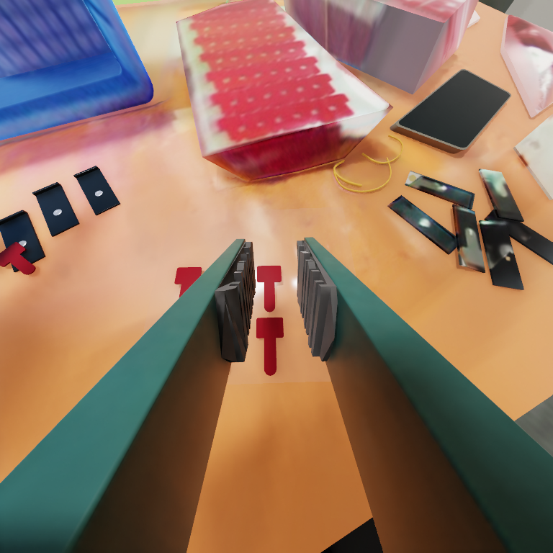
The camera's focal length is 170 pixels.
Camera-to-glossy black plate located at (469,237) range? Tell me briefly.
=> Estimated at 5.7 in.
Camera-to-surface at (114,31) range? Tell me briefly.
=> Estimated at 6.3 in.
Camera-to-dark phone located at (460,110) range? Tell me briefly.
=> Estimated at 7.8 in.
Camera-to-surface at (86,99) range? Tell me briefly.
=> Estimated at 7.3 in.
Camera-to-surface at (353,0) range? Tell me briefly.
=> Estimated at 7.6 in.
